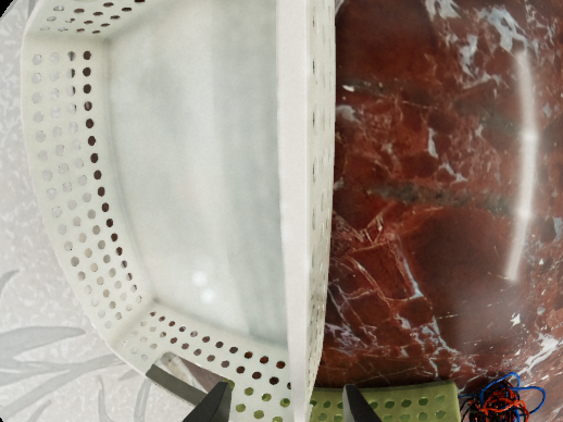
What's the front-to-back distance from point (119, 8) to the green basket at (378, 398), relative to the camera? 2.5 in.
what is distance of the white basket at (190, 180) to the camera 6.3 in.
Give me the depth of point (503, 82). 2.9 in.
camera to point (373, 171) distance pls 4.7 in.
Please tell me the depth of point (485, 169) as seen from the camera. 3.7 in.
